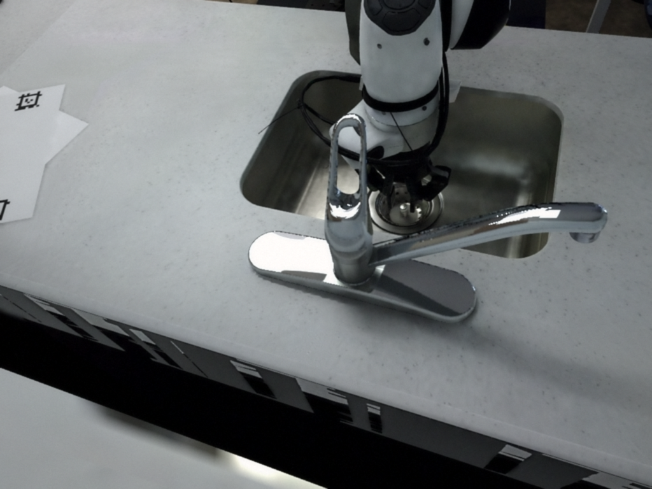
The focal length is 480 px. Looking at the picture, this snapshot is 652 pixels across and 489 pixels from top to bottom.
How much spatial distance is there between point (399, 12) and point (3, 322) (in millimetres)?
719

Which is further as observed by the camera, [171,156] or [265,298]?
[171,156]

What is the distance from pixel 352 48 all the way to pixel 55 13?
27.46 inches

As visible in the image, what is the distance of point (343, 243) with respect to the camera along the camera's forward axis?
0.448m

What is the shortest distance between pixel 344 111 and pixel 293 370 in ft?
1.769

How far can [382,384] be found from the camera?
1.509 feet

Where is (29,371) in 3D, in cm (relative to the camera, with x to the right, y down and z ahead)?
(-86.1, 36.9, 139.5)

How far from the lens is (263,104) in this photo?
0.702 m

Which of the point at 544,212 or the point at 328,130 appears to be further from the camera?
the point at 328,130

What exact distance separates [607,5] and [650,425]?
6.236 ft

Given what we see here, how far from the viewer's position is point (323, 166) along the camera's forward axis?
2.705 ft

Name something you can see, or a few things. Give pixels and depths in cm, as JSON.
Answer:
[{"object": "tap plate", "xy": [447, 304], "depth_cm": 48.5}, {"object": "tap handle", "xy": [340, 220], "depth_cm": 44.4}, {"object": "chrome tap spout", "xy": [496, 226], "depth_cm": 39.3}]

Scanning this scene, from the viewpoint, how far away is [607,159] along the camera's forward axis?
575mm

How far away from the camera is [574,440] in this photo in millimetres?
415

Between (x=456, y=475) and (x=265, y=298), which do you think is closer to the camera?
(x=265, y=298)

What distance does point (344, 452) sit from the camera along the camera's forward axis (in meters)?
1.238

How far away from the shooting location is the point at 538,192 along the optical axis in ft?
2.370

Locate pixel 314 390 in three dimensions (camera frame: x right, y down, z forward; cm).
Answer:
(-1.1, 13.5, 44.3)
